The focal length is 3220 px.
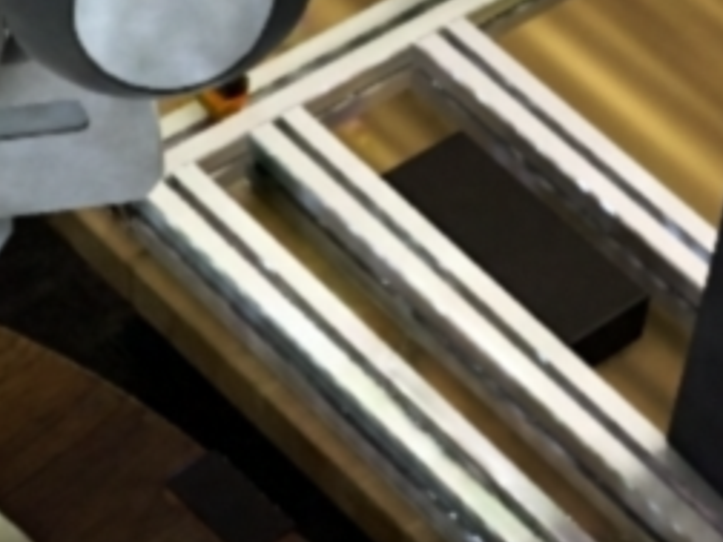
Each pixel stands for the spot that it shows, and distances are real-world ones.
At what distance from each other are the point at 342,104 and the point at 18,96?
24.93 inches

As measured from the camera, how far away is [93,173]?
3.905 feet

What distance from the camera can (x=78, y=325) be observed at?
9.072 feet

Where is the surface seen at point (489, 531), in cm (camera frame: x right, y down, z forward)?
(6.2, 12.7, 156.7)

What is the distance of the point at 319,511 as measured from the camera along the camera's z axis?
2.655 metres

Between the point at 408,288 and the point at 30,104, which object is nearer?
the point at 30,104

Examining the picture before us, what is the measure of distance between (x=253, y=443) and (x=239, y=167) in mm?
972

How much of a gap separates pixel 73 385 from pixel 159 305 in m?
0.372

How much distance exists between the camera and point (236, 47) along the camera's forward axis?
102.1 centimetres

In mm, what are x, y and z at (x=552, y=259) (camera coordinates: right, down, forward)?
(100, -6, 1688)

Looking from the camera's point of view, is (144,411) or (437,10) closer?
(144,411)

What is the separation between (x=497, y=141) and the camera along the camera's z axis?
5.811 ft

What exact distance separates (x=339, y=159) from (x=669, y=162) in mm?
195

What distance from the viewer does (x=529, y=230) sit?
170.1 centimetres

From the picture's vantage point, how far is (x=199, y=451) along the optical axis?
131.6cm

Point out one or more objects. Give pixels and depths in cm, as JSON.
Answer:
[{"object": "flat black block", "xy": [460, 173], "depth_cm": 172.4}]

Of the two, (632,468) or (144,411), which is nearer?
(144,411)

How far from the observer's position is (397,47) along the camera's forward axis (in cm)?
178.2
